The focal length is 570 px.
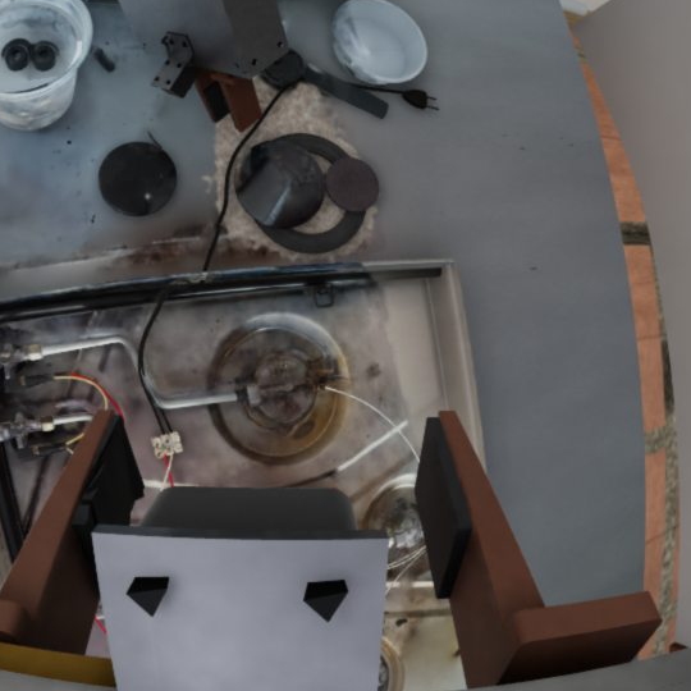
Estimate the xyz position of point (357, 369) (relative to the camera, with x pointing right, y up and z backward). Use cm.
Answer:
(1.1, -2.2, -53.5)

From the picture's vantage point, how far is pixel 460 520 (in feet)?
0.348

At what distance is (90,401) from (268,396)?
15.1 centimetres

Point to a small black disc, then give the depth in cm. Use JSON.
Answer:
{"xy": [131, 192], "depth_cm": 47.5}

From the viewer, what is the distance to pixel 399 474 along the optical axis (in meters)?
0.551

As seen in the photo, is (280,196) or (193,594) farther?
(280,196)

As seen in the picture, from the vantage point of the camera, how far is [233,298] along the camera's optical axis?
490mm

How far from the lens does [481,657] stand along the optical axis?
92mm

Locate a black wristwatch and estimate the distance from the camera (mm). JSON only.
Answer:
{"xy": [334, 86], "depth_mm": 562}

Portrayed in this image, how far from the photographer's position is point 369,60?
58.3 centimetres

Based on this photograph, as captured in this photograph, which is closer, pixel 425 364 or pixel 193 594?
pixel 193 594

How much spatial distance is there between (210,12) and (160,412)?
31.6 centimetres

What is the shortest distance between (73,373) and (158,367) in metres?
0.072

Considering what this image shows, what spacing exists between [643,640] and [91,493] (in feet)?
0.360

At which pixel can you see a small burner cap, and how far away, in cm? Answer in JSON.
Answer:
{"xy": [343, 177], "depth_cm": 55.1}

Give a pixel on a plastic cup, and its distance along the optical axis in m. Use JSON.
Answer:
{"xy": [10, 28], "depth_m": 0.388}

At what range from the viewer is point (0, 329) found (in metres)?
0.404

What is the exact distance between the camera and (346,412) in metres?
0.530

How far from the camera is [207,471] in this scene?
473 mm

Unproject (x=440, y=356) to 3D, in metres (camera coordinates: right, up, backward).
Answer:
(0.097, -0.011, -0.578)

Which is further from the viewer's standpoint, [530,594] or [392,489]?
[392,489]
